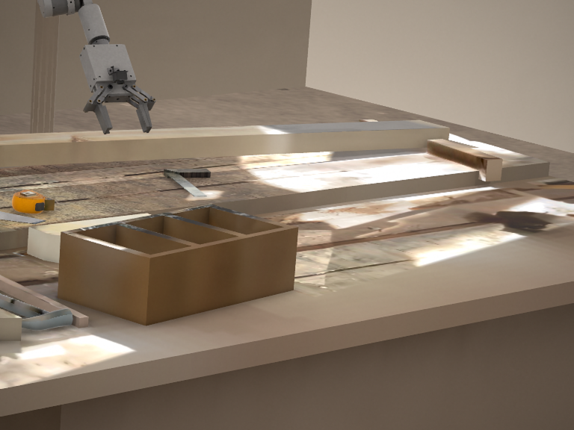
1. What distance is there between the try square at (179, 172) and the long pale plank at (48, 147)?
My estimate is 0.32 metres.
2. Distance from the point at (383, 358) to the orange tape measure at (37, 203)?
Looks like 0.77 metres.
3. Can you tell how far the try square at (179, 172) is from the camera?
Depth: 4.83 metres.
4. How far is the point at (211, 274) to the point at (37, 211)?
The distance is about 0.60 metres.
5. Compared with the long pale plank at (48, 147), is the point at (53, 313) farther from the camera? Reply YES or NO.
NO
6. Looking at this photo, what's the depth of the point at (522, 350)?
About 4.43 metres.
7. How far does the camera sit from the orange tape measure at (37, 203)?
4.41 metres, roughly.
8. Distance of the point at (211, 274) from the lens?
About 3.94 metres from the camera.
